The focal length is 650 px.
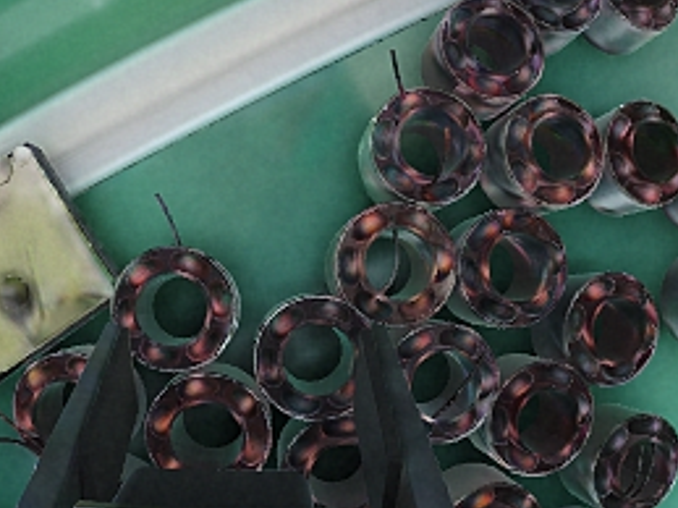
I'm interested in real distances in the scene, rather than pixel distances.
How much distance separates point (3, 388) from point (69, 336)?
3.8 centimetres

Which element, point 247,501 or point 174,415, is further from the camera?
point 174,415

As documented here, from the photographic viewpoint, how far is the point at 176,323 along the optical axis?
0.822 ft

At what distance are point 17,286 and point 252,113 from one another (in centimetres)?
11.8

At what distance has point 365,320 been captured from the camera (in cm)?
22.7

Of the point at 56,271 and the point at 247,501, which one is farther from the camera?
the point at 56,271

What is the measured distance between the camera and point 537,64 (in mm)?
246

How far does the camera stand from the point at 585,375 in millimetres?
236

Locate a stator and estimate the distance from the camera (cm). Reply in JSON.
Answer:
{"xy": [642, 145], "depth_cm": 26.6}

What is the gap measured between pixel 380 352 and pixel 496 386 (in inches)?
3.39

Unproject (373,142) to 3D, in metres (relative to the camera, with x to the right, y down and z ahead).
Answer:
(0.013, -0.040, 0.232)

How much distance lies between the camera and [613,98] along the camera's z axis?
28.0cm

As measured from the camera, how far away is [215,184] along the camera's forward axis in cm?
25.5

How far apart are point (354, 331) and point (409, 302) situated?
0.072ft

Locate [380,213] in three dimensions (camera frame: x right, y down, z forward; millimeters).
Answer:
(15, -14, 229)

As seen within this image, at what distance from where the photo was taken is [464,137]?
0.230m

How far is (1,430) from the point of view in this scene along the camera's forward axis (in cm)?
23.9
